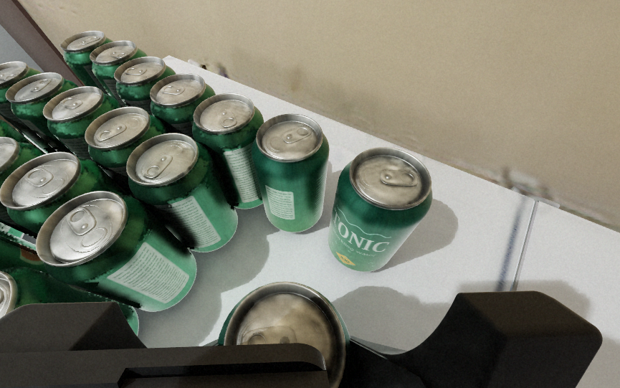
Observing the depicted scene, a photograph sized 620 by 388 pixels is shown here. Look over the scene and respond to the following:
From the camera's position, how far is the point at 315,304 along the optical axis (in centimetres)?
12.4

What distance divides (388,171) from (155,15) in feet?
2.31

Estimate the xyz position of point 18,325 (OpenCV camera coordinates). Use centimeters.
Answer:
(-5.1, 2.3, 3.7)

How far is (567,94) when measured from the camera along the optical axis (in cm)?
28.0

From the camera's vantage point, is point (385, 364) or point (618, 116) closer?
point (385, 364)

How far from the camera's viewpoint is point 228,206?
234mm

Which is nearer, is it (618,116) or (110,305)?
(110,305)

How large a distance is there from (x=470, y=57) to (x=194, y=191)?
0.33 metres

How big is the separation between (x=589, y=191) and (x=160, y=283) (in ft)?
1.60

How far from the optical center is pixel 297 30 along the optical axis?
38.9cm

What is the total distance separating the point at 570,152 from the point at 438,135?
0.452 ft

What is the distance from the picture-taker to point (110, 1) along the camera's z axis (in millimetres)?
624

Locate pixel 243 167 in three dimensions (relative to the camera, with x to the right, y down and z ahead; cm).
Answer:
(-6.5, -2.4, 22.5)

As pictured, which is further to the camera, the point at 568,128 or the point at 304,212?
the point at 568,128

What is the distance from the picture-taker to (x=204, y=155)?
0.19 m

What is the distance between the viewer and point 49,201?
15.2cm

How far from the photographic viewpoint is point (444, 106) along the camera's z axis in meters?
0.35
